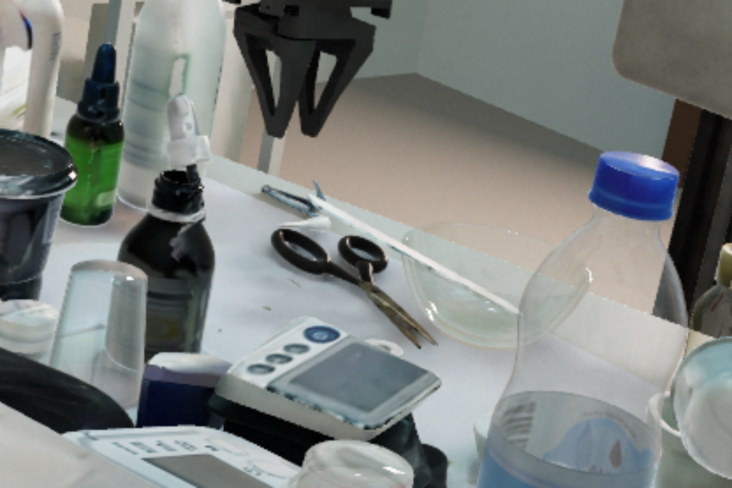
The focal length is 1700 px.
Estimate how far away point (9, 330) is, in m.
0.877
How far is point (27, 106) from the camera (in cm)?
106.6
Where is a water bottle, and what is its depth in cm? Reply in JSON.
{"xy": [629, 332], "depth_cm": 63.3}
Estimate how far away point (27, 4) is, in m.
1.050
